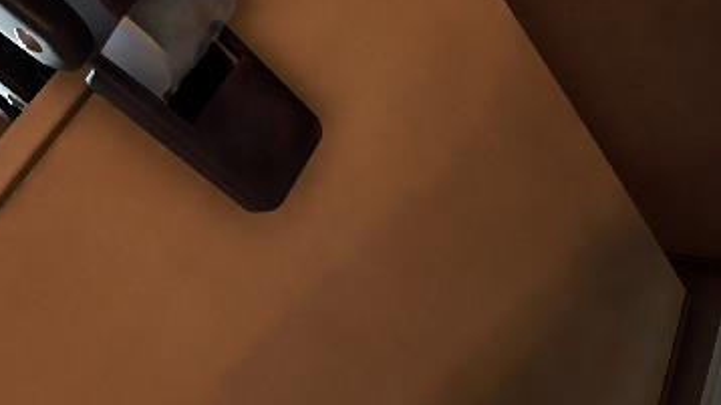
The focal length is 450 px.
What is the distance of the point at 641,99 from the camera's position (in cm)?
18.9

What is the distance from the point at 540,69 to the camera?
148 mm

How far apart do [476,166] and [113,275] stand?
9.3 cm

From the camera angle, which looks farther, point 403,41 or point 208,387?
point 403,41

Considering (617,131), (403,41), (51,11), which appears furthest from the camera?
(617,131)

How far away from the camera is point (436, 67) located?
0.383 ft

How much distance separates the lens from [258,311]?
0.08m

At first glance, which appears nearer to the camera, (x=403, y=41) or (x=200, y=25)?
(x=200, y=25)

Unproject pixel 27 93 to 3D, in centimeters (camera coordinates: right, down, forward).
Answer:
(-6.2, -2.0, 7.3)

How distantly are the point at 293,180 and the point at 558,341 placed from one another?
0.11 m

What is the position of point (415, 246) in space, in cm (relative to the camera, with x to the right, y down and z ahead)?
(1.1, 1.1, 11.0)

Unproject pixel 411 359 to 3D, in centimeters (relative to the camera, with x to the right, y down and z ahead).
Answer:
(1.0, 3.6, 10.8)

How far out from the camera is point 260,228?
3.24 inches

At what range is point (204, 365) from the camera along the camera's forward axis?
0.07 metres

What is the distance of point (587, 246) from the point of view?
16.3 centimetres

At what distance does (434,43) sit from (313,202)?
5.3 cm

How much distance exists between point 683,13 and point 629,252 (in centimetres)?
7.7

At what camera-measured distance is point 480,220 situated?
0.414ft

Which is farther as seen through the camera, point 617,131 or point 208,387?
point 617,131

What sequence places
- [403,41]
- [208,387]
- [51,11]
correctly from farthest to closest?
[403,41] > [208,387] > [51,11]

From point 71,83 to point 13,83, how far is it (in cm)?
2.3

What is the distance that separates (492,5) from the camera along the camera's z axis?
0.436ft

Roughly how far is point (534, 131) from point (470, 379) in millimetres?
71
